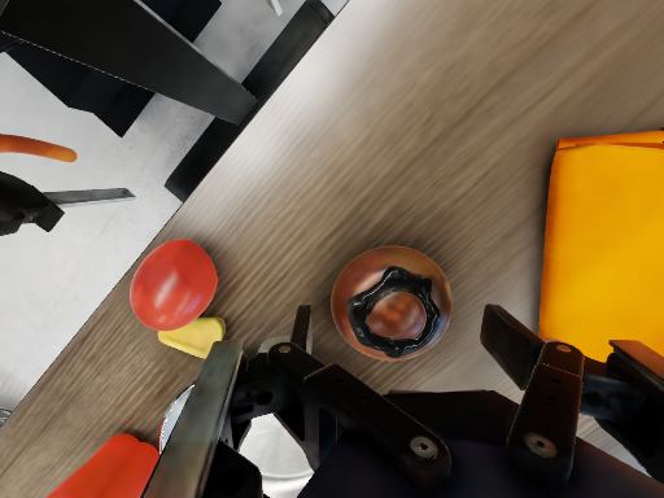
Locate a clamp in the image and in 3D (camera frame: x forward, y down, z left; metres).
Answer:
[16, 201], at (0.231, -0.036, 0.239)

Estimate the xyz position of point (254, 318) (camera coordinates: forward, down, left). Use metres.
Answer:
(0.186, 0.042, 0.047)

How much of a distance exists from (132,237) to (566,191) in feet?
3.394

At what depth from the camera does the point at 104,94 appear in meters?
0.667

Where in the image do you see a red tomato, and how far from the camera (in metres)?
[171, 296], 0.142 metres

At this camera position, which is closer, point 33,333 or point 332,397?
point 332,397

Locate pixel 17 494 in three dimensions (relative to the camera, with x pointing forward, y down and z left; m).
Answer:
(0.227, 0.183, 0.234)

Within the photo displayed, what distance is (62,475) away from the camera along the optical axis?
0.726 ft

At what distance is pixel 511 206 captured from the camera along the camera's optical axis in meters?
0.167

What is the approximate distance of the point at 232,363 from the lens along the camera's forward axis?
3.77 inches

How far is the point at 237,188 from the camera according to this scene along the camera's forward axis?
166 mm

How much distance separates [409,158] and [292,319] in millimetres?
114

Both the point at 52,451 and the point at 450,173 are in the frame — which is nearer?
the point at 450,173

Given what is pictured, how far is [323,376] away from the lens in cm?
8.9

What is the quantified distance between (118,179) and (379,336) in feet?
3.198

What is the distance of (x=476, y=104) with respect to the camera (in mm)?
154

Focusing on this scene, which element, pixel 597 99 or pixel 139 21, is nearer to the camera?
pixel 597 99

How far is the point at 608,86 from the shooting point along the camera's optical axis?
15.1 cm

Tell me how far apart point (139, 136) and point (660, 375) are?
102.8 cm
